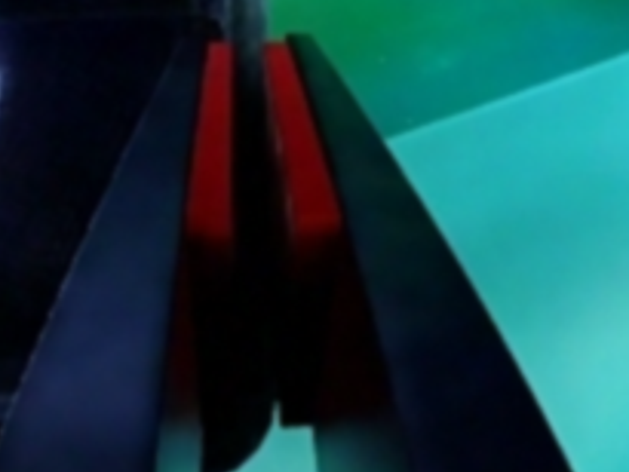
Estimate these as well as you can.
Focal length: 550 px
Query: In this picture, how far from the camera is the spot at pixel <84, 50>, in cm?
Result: 9.5
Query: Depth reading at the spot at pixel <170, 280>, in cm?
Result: 2.9
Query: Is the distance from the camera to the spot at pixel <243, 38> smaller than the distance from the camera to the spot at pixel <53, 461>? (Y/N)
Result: N
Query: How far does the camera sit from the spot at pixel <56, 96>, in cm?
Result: 9.3
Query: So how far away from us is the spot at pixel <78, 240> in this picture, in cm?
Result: 8.8
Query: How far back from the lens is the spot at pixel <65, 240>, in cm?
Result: 8.8
